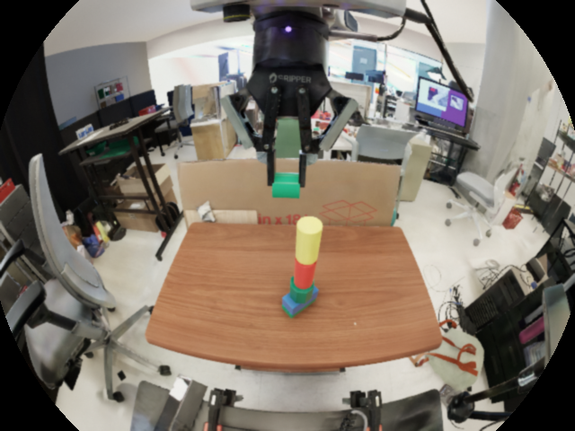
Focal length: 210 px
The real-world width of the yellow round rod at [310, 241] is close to 2.9cm.
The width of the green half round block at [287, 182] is 2.9cm.
